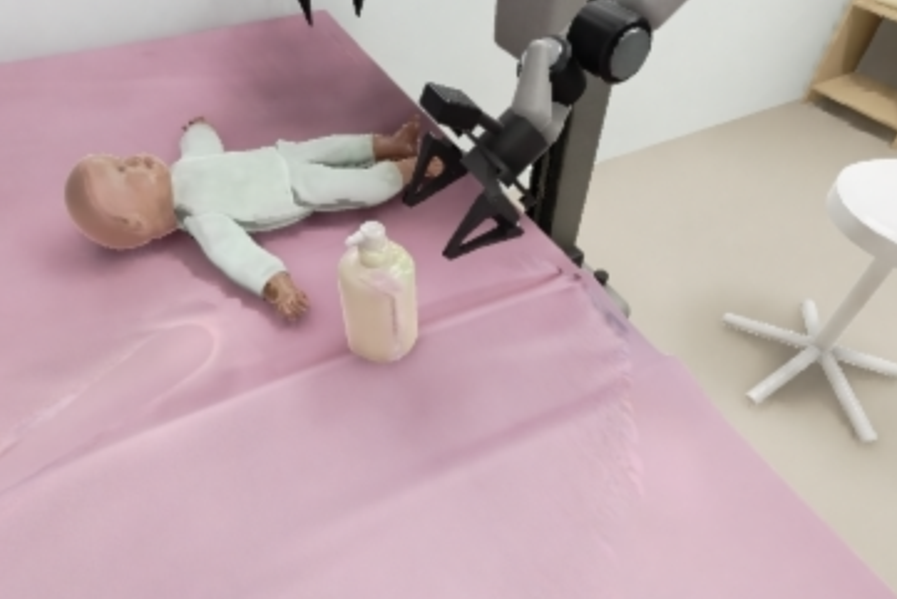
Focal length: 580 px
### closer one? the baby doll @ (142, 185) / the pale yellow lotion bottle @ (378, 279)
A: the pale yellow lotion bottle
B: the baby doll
A: the pale yellow lotion bottle

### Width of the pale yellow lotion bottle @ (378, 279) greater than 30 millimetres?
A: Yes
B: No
A: Yes

